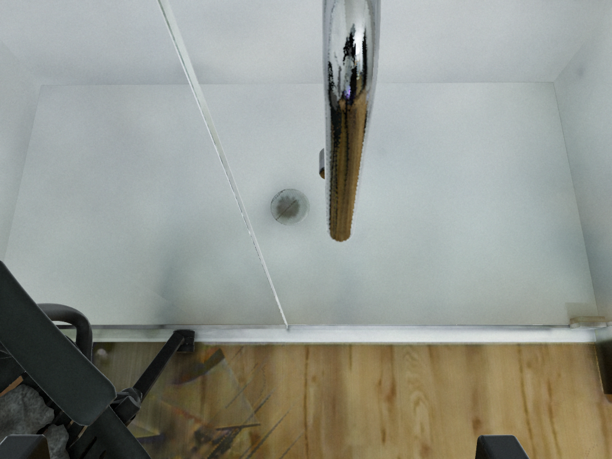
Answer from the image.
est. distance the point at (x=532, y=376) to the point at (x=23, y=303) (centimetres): 112.6
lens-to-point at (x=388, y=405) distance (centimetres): 116.6
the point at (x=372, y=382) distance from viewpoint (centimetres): 118.4
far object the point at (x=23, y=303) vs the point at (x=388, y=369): point at (x=388, y=369)
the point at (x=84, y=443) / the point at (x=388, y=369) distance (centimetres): 72.5
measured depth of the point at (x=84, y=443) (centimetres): 70.4
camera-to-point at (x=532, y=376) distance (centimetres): 118.4
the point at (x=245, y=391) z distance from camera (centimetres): 118.1
